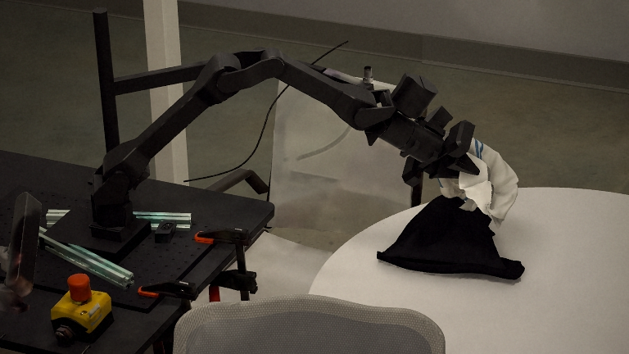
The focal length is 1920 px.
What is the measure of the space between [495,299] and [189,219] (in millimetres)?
576

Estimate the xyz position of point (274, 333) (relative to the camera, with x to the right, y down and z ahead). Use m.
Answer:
(-0.061, 0.241, 2.966)

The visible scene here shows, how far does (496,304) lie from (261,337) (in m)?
0.65

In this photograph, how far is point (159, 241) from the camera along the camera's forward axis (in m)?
3.47

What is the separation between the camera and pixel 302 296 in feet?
9.68

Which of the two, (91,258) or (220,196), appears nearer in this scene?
(91,258)

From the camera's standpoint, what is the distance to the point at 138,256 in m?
3.43

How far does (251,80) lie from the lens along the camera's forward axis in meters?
3.30

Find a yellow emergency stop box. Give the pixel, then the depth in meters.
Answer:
(83, 312), 3.194 meters

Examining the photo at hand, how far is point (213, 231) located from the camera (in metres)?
3.46

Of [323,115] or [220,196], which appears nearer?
[220,196]

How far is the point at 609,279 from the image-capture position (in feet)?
11.59

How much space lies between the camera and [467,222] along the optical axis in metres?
3.64

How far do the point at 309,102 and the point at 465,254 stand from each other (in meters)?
0.76

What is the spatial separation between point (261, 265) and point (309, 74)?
96.1 centimetres

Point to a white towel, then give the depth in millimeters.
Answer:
[491,180], 3540 millimeters

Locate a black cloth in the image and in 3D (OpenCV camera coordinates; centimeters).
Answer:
(439, 229), at (23.7, 10.0, 363.9)

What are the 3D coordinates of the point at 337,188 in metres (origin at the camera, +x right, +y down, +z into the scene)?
(0.050, 0.026, 4.238)

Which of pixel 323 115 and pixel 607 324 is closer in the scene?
pixel 607 324

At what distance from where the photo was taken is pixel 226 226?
3.54 m
